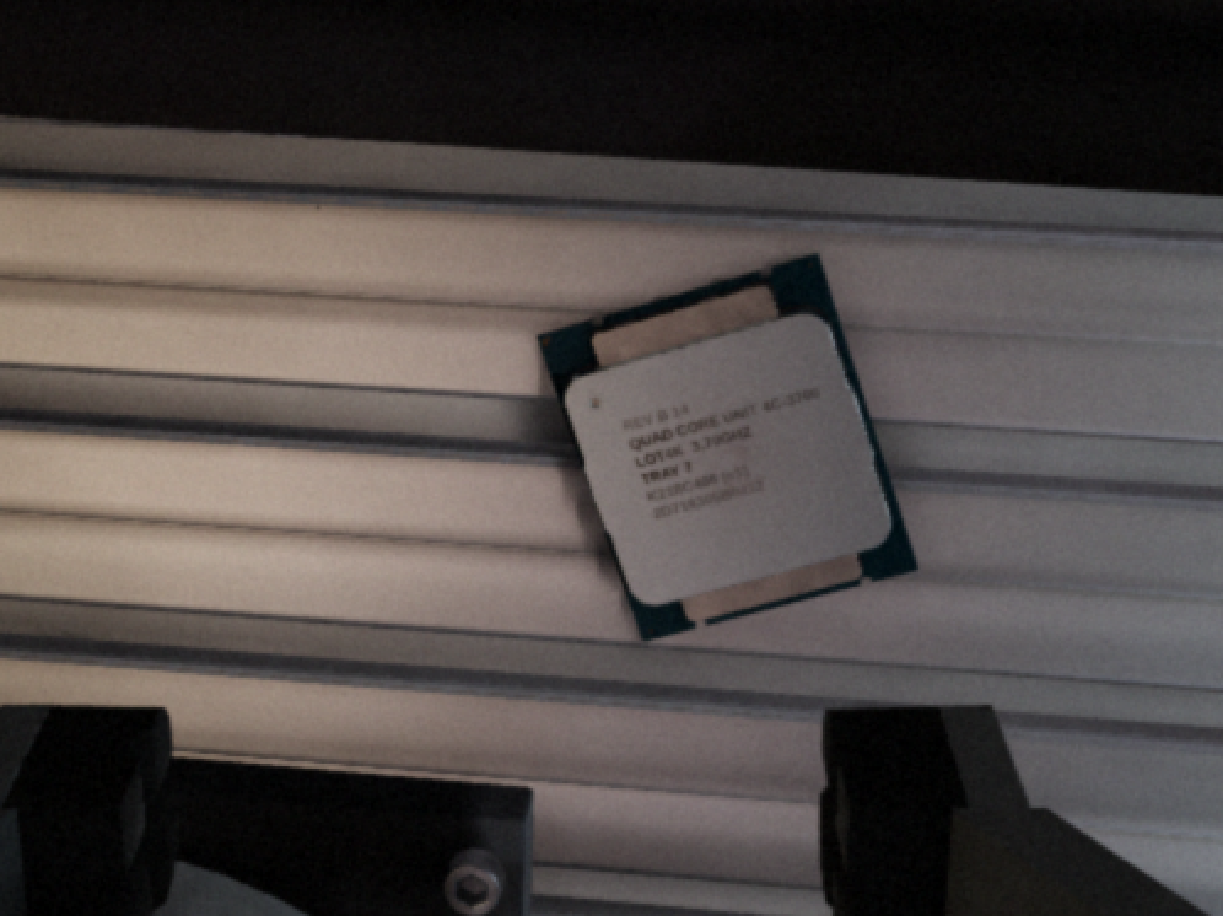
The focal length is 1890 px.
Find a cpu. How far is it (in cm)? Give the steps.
Pixel: (801, 507)
Edge pixels: (677, 294), (776, 606)
Size in pixels = sqrt((776 - 677)^2 + (606 - 294)^2) = 327 px
Physical size: about 5.2 cm
Distance from the camera = focal length * physical size / size in pixels = 1890 * 5.2 / 327 = 30.1 cm
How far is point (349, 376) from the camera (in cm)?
29.7
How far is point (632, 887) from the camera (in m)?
0.32
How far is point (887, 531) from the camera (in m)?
0.29
